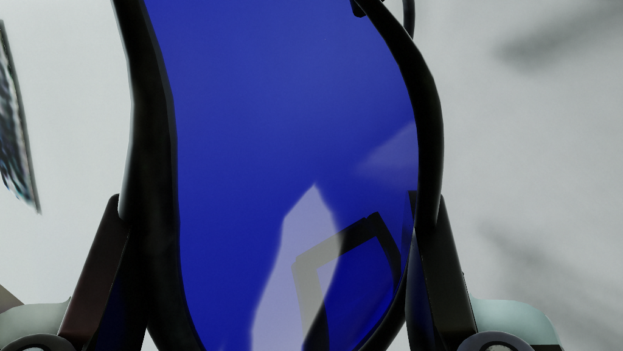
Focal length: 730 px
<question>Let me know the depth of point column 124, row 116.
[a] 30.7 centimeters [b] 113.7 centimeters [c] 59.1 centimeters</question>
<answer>[a]</answer>
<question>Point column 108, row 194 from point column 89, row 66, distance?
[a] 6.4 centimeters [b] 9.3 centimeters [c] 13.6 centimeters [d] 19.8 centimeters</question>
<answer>[a]</answer>
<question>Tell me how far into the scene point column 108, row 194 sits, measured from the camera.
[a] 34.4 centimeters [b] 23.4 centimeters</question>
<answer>[a]</answer>
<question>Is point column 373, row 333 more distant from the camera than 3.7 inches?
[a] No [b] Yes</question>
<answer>[b]</answer>
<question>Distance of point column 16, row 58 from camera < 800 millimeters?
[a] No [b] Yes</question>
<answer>[b]</answer>
